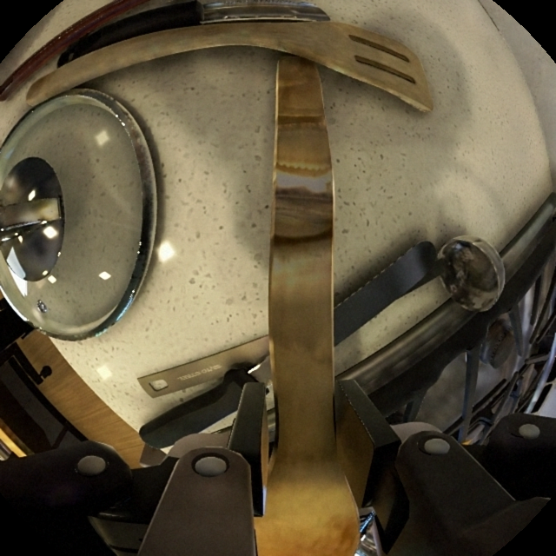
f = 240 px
Looking through the camera, the stove grates seen at <408, 393> is about 14.2 cm away.
Along the camera's viewing axis, the metal ladle seen at <466, 260> is 15.4 cm out.
Between the slotted wooden turner seen at <319, 47> and the spot at pixel <444, 246>, the more distant from the lens is the spot at pixel <444, 246>.
distance from the stove grates seen at <408, 393> to the glass lid seen at <56, 202> is roughly 24.9 cm
Measured from the camera, the black handled utensil seen at <301, 9> sits behind the spot at pixel <387, 494> by 5.7 cm.
